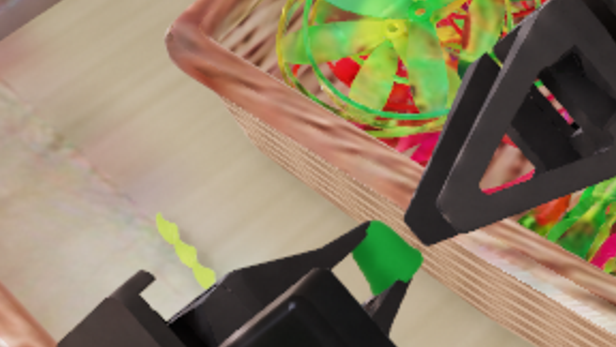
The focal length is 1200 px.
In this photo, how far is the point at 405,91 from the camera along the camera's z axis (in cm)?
68.2

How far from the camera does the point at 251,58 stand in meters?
0.689

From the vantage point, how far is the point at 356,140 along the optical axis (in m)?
0.586

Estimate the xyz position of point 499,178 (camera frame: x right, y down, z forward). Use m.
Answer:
(0.109, 0.003, 0.679)

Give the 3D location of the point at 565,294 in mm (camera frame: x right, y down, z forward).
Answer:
(116, 55, 538)

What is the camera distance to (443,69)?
616mm

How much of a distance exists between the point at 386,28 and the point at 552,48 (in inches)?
9.20

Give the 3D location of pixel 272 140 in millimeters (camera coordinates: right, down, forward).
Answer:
(-19, -18, 666)

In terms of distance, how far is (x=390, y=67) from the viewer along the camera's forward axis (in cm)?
66.2

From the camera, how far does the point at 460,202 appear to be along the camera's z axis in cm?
41.1

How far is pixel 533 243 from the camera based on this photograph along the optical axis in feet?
1.788

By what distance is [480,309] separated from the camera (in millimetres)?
637

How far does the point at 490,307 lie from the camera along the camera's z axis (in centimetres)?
62.3
